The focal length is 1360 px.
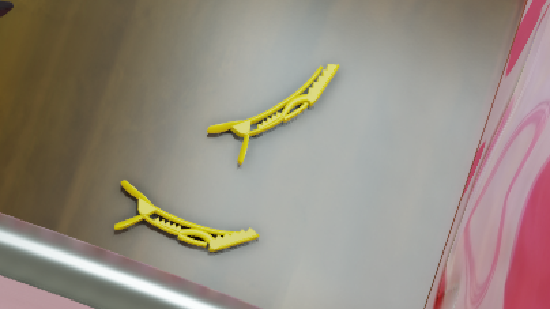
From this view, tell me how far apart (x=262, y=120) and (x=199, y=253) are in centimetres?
11.6

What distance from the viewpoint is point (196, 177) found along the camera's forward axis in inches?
41.75

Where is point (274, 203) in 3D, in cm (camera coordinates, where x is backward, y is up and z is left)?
(-106.0, -3.8, 0.1)

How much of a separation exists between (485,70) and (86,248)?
76.5 cm

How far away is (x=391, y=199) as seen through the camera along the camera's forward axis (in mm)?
1066

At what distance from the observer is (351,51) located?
1.090m

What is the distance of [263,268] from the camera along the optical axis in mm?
1049

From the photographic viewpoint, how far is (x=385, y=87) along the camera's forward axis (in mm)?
1085

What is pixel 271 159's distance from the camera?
3.500 ft

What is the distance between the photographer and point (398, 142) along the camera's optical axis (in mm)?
1076

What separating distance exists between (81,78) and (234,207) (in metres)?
0.159

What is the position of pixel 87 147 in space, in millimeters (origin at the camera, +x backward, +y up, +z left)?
(-1060, 5, 146)

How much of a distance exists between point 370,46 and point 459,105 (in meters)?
0.085

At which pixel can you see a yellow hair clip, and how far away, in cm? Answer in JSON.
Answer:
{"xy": [293, 101], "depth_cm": 106.6}

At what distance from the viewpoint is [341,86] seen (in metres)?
1.083
